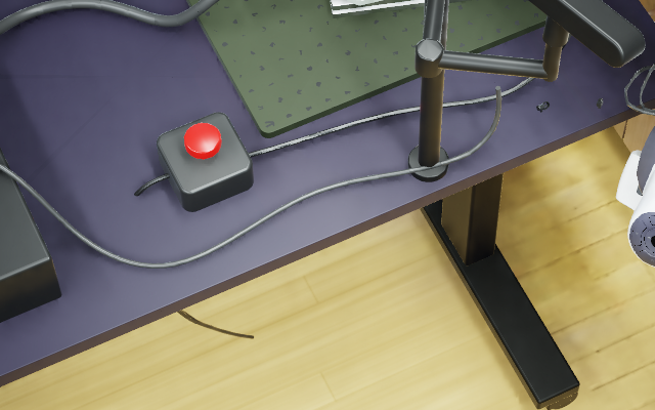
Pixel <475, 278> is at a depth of 2.97 m.
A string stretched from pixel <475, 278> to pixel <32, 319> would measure 1.08 m.
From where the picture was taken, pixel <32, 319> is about 2.06 m away.
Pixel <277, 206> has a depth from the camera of 2.13 m.
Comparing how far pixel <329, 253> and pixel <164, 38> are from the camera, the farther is pixel <329, 253>.
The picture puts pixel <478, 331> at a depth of 3.03 m.
